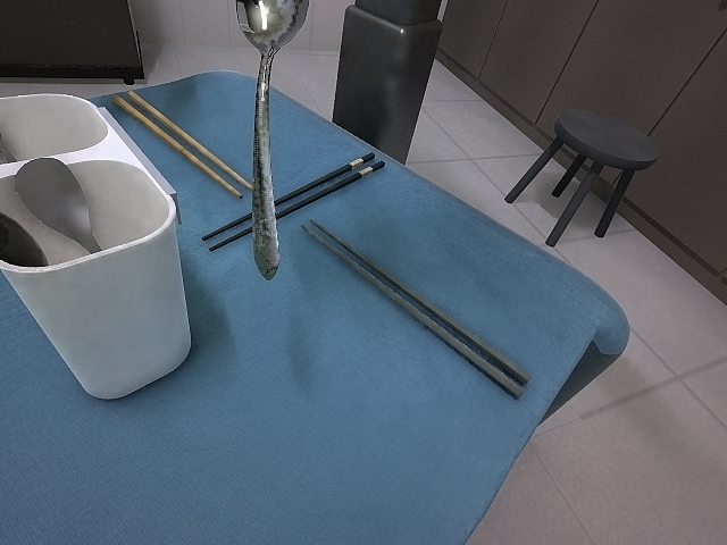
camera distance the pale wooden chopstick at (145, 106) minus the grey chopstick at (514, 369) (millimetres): 172
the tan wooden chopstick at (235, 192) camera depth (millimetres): 411
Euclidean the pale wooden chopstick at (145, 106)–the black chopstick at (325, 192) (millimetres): 255
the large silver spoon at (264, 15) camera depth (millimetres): 206
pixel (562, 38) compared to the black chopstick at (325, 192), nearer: black chopstick at (325, 192)
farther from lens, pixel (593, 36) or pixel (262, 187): pixel (593, 36)
